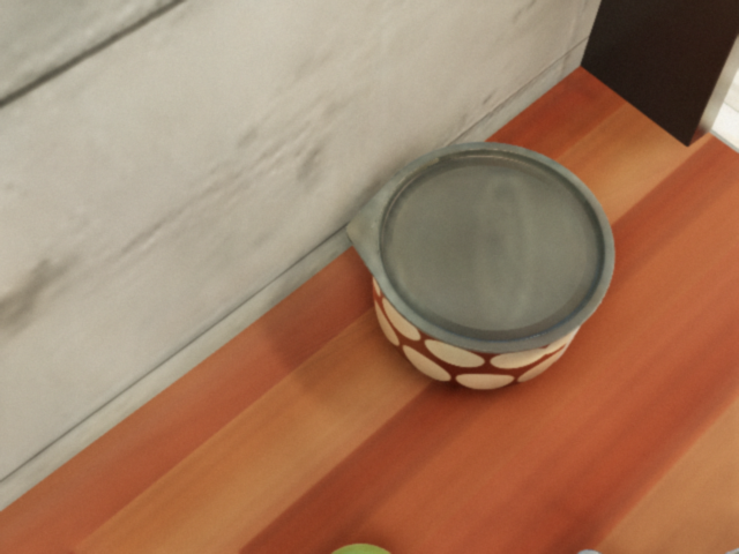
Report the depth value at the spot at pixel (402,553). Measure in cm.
~21.3 cm
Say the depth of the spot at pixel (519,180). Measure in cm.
~23.2 cm
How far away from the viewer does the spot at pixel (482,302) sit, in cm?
~21.4 cm
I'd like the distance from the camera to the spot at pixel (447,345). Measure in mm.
~210 mm
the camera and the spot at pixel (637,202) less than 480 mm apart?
yes
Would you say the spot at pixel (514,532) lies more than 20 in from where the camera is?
no
